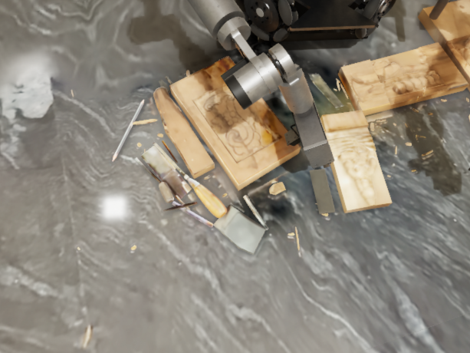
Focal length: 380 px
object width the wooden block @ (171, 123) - 5.6 cm
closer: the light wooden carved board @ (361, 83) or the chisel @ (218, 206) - the chisel
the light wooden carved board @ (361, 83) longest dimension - 29.3 cm
